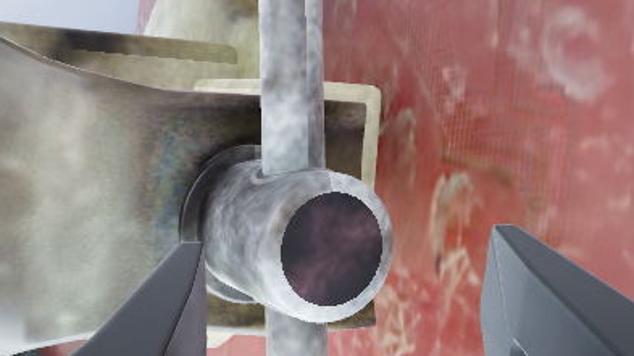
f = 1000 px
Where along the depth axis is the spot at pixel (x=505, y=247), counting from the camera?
4 inches
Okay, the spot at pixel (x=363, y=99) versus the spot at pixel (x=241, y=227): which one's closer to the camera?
the spot at pixel (x=241, y=227)
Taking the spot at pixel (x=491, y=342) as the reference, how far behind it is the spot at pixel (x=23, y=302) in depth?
3 inches
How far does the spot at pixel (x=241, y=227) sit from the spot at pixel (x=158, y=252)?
1 inch
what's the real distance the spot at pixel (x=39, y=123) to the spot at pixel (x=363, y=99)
4 inches
